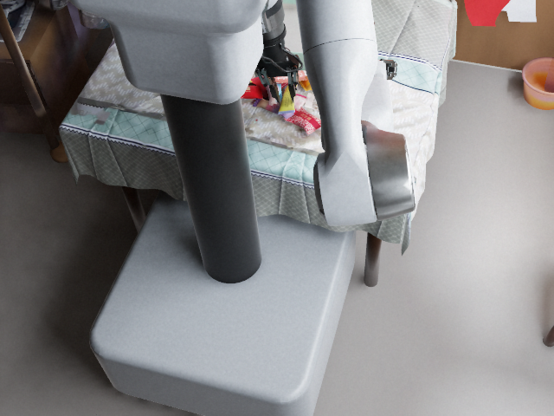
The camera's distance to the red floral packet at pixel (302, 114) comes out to 5.0 ft.
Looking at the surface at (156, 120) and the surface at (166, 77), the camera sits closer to the surface at (166, 77).
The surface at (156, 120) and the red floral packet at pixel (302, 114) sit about 1.1 ft from each other.
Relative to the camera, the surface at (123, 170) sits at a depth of 5.3 ft.
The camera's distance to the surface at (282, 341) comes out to 4.8 ft.
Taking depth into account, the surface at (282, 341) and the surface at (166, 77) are 2.1 ft apart.
